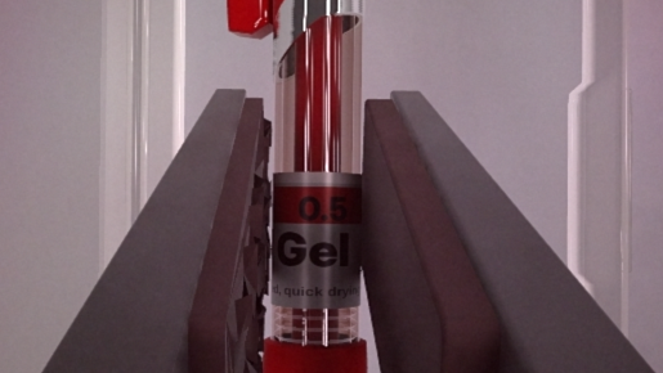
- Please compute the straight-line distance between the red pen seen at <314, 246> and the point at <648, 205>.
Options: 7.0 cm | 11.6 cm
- 7.0 cm
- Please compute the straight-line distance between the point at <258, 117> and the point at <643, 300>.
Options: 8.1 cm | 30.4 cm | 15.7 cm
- 8.1 cm
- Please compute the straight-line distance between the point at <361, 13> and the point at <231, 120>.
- 2.2 cm
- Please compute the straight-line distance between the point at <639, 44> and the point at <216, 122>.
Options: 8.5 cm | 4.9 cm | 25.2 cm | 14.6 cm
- 8.5 cm
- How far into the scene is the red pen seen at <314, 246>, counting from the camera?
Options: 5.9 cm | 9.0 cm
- 9.0 cm
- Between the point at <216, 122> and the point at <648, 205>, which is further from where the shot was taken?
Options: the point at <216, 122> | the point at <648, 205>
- the point at <648, 205>
